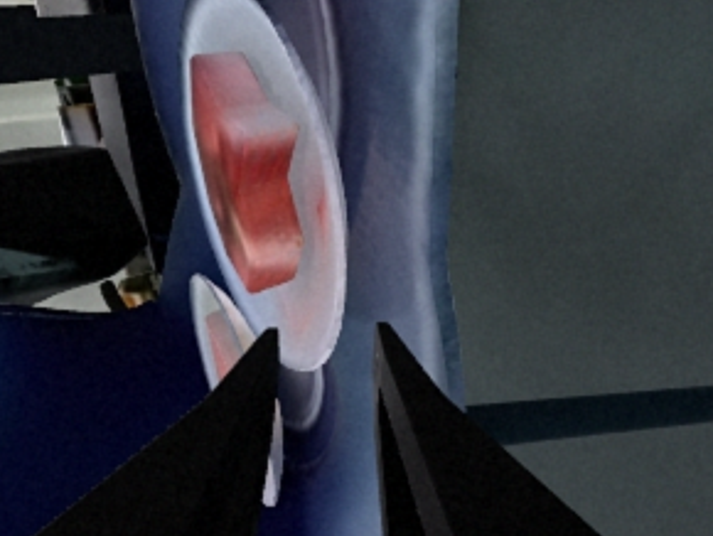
Q: What is the depth value of the point at (473, 483)? Round it.
A: around 0.06 meters
Q: Distance of the point at (173, 379) relative to the point at (143, 328)? Round it.
A: around 0.07 meters
Q: The point at (286, 15): more than 0.07 meters from the lens or not?
A: yep
Q: Is the point at (173, 379) more remote from the camera than the red chunk at (224, 138)?
A: yep
Q: Please compare the point at (252, 217) and the point at (229, 512) and say which is nearer to the camera.
A: the point at (229, 512)
Q: Camera-to-point at (367, 330) range? Round it.
A: around 0.22 meters
Q: What distance is the point at (143, 328) from the camera at? Round it.
A: around 0.48 meters
